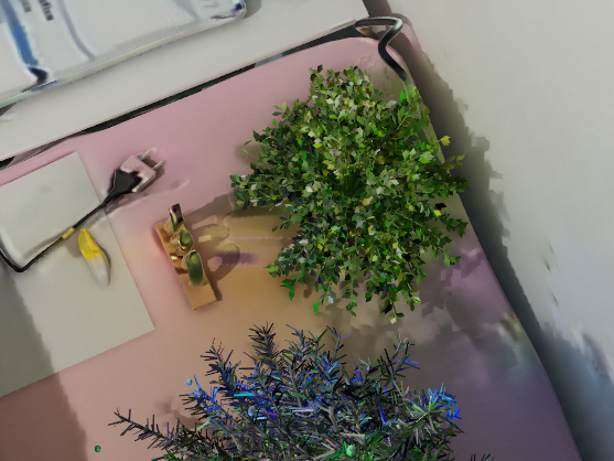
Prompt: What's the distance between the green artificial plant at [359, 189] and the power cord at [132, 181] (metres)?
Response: 0.24 metres.

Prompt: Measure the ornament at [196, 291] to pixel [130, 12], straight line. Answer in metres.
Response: 0.32 metres.

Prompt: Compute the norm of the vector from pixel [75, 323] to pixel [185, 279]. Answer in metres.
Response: 0.13 metres.

